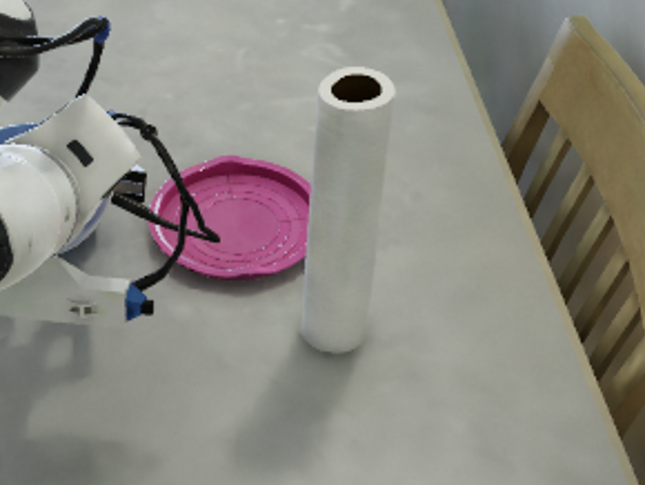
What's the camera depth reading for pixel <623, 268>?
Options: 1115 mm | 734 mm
1115 mm

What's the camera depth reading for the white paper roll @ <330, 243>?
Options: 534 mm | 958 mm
958 mm

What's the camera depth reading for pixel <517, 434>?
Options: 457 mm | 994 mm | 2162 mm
994 mm

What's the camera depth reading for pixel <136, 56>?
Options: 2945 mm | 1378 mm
1378 mm

